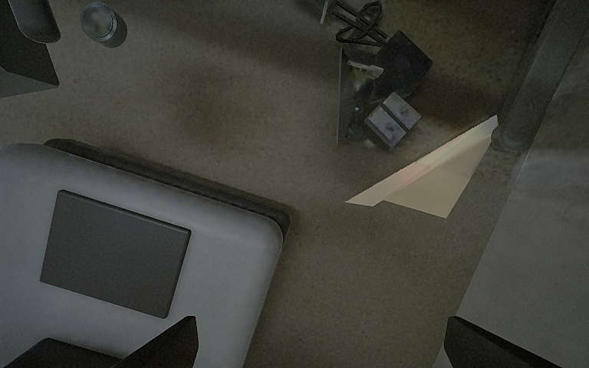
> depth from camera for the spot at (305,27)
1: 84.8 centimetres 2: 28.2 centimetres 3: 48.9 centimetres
3
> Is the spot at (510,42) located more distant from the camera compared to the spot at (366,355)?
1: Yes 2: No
2
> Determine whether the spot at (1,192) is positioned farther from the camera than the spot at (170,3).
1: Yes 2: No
2
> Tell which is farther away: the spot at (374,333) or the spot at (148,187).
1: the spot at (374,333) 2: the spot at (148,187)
1
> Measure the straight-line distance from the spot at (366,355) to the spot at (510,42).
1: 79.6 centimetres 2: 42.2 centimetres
1
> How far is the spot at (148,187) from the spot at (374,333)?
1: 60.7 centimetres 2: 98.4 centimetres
1
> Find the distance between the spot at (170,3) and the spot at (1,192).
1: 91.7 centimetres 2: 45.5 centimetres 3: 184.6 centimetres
2
